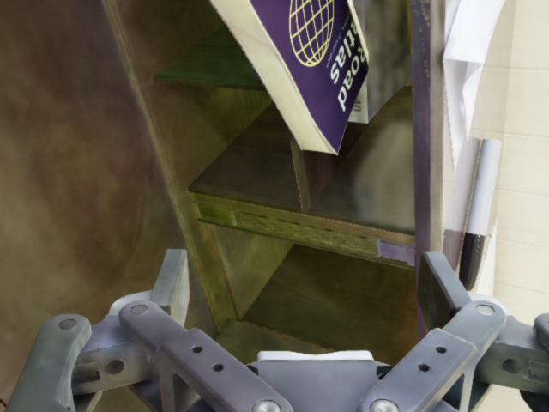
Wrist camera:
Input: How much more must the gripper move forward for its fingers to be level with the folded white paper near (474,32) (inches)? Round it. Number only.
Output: 6
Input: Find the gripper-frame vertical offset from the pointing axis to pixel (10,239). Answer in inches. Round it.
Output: down 3
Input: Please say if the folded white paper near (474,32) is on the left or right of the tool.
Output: right
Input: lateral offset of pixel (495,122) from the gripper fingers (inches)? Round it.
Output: right 8
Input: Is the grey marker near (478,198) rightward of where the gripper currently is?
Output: yes
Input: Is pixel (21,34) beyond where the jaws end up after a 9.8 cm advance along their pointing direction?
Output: yes
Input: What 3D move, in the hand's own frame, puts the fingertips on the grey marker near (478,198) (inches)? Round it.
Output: right 7; down 4; forward 11
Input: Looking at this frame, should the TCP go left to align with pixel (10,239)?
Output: yes
